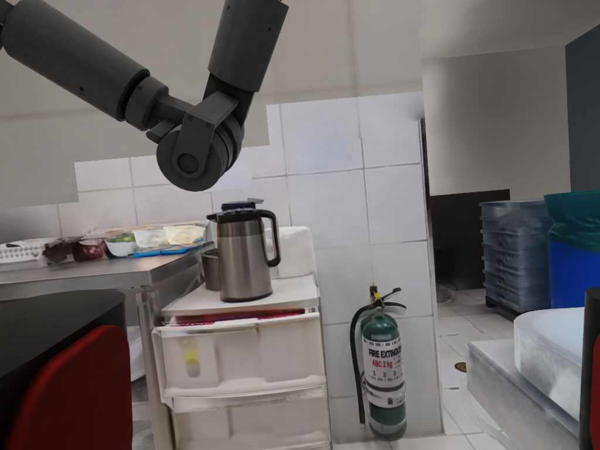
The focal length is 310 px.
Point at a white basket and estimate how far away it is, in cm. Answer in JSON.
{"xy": [18, 256], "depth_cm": 90.2}
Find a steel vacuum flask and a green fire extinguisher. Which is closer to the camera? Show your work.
Steel vacuum flask: at (248, 282), depth ≈ 78.8 cm
Green fire extinguisher: at (386, 376), depth ≈ 109.5 cm
Comparison: 78.8 < 109.5
Closer to the camera: steel vacuum flask
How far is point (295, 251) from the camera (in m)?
1.014
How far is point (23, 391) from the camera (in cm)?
4.1
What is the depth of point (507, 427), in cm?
18.0
